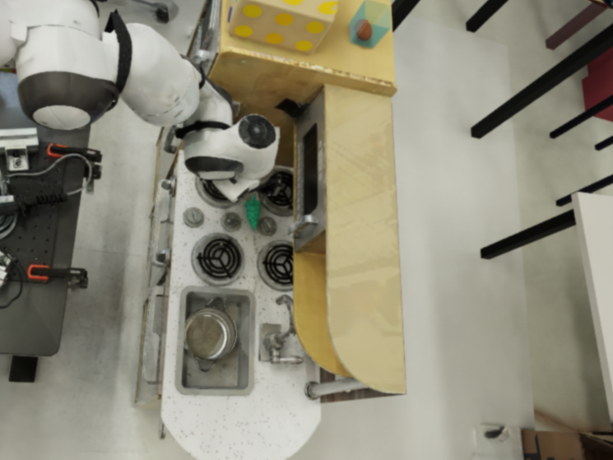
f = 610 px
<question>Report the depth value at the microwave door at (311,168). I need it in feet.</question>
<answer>4.3 feet</answer>
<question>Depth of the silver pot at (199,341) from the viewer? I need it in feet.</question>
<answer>4.9 feet</answer>
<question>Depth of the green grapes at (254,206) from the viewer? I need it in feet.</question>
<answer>5.1 feet</answer>
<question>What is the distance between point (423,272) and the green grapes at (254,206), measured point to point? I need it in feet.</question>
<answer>3.5 feet</answer>
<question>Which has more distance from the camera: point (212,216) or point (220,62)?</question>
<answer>Point (212,216)</answer>
